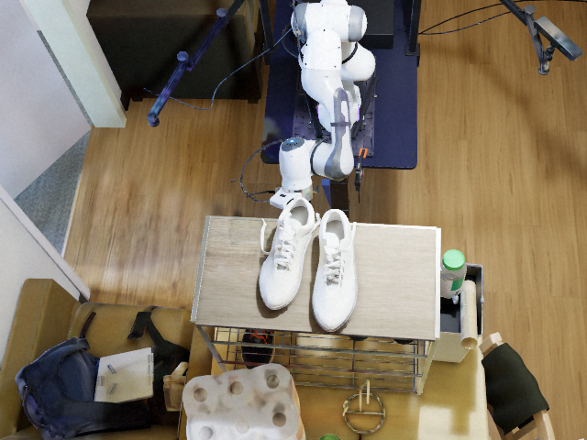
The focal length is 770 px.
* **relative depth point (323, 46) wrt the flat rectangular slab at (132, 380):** -0.58 m
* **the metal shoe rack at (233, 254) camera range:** 2.04 m
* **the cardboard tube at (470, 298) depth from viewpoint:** 2.23 m
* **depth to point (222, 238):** 2.06 m
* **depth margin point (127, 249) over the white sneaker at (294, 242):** 1.67 m
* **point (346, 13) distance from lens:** 2.19 m
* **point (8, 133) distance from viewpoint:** 3.46 m
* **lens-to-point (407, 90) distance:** 2.91 m
